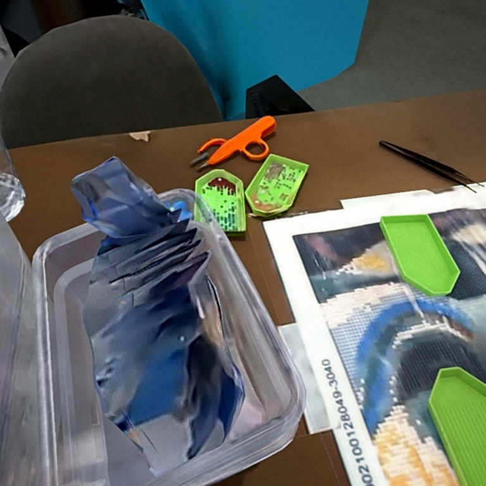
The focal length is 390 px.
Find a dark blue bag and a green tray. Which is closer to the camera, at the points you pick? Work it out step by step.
Dark blue bag: at (197, 282), depth ~ 23.8 cm
Green tray: at (271, 185), depth ~ 41.4 cm
Comparison: 23.8 < 41.4
Closer: dark blue bag
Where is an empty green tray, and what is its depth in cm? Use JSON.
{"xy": [417, 254], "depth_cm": 35.6}
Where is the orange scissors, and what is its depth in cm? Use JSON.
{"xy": [252, 132], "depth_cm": 45.4}
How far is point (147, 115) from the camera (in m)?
0.77
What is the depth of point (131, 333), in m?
0.21
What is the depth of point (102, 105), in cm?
71.1
